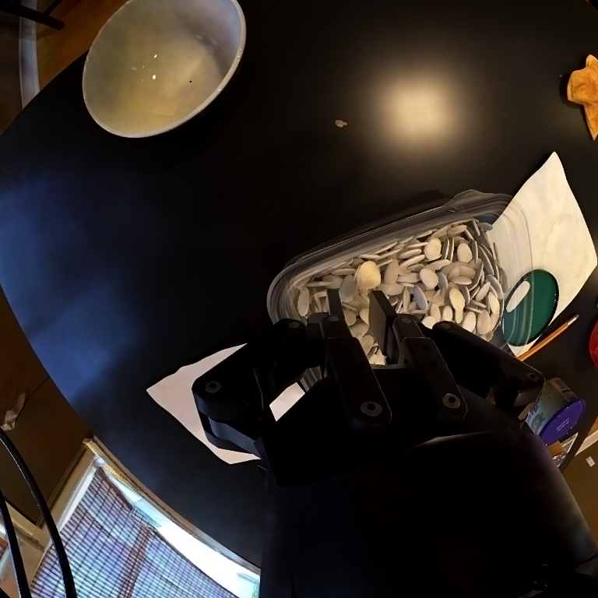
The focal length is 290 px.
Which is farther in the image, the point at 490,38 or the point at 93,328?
the point at 93,328

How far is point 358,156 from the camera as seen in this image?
195 mm

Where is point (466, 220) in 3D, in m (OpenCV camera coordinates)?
(0.122, -0.057, 0.179)

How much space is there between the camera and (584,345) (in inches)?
10.40

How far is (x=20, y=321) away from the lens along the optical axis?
0.886ft

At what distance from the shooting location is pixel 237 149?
0.194 meters

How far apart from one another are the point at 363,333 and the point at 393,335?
74 mm

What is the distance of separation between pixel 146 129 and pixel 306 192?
0.125 m

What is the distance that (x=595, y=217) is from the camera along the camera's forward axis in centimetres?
19.3

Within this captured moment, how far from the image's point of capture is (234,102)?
178 millimetres

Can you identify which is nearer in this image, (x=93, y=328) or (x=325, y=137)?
(x=325, y=137)

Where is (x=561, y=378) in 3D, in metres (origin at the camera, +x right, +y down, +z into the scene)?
(0.390, 0.119, 0.288)

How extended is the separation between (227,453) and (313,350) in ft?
0.969

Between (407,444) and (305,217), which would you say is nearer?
(407,444)

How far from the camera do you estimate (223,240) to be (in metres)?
0.225

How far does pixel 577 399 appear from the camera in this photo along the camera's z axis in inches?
9.03

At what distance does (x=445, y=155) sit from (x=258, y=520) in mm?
642
